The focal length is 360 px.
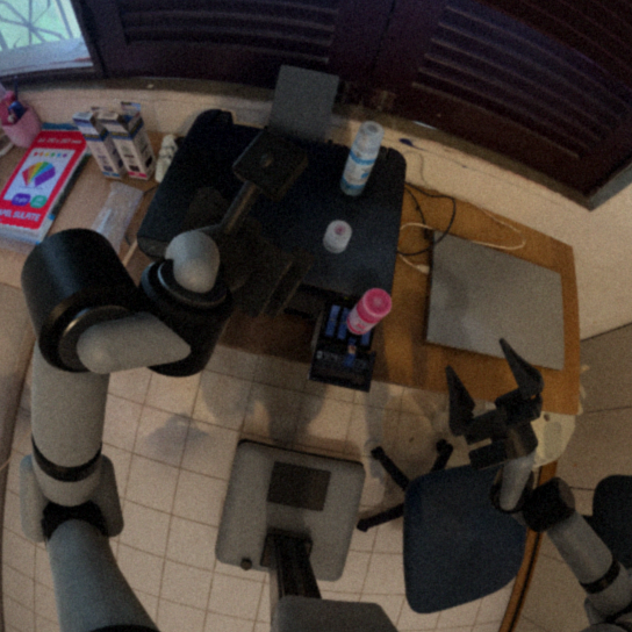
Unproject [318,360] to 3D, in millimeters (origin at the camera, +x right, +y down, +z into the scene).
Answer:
(4, 64, 518)

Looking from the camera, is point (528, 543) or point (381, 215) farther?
point (528, 543)

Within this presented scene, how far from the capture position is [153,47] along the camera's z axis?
1.749ft

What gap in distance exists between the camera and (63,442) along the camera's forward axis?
0.652ft

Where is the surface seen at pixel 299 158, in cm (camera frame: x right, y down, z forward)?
(-1.2, -11.3, 24.4)

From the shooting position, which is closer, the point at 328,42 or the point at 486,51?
the point at 486,51

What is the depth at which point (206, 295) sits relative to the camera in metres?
0.19

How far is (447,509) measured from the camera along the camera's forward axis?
0.87 metres

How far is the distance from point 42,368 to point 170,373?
0.263ft

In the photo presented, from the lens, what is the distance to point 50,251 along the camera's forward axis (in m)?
0.15

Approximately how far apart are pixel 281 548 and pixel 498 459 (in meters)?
0.84

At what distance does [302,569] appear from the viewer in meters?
0.80

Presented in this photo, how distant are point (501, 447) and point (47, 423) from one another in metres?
0.39

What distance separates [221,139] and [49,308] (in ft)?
1.63

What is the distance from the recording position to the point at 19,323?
119.0cm

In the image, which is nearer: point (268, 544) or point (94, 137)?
point (94, 137)

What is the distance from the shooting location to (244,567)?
1016 mm
